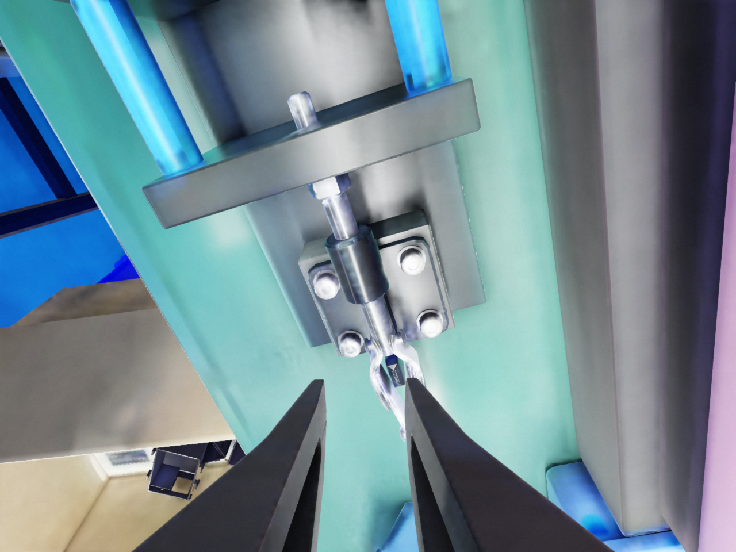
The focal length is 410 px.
the point at (400, 165) depth estimate:
0.193 meters
the black housing @ (167, 463) depth from viewpoint:
0.829 meters
real distance the point at (400, 165) to the black housing @ (167, 463):
0.874 meters
farther of the point at (229, 418) and the point at (144, 411):
the point at (144, 411)
depth reading for the point at (675, 56):
0.127 meters
the point at (42, 152) camera distance:
0.778 meters
depth reading for the point at (659, 535):
0.243 meters
depth at the point at (342, 384):
0.275 meters
